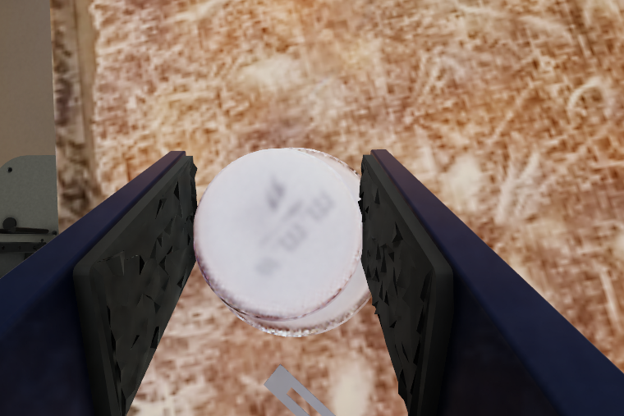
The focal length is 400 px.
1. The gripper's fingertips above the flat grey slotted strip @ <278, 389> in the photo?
yes
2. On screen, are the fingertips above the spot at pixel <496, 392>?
yes
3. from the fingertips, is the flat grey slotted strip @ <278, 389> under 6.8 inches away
yes
